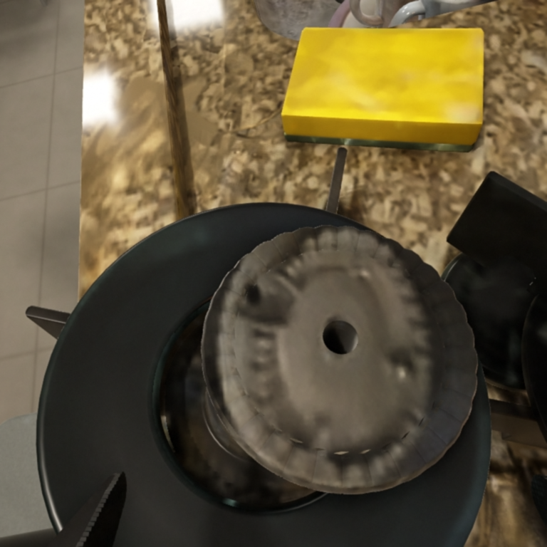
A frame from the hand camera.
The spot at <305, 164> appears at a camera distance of 274 millimeters.
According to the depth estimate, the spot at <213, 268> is 160 millimeters from the camera.
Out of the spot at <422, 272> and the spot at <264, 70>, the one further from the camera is the spot at <264, 70>.
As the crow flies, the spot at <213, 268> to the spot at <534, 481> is 113 millimeters.
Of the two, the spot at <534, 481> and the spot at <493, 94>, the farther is the spot at <493, 94>.
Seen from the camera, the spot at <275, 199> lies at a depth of 266 millimeters.
